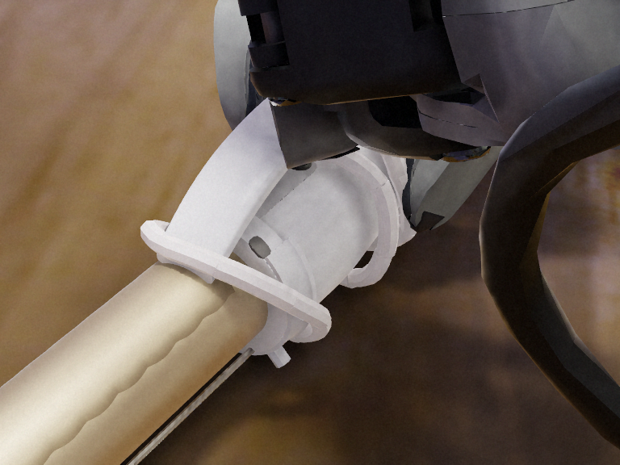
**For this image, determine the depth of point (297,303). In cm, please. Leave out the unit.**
24.2

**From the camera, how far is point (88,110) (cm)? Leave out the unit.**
35.9

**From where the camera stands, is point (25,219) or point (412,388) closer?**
point (412,388)

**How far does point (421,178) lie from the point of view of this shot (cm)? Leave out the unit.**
27.4

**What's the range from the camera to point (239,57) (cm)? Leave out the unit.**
28.0

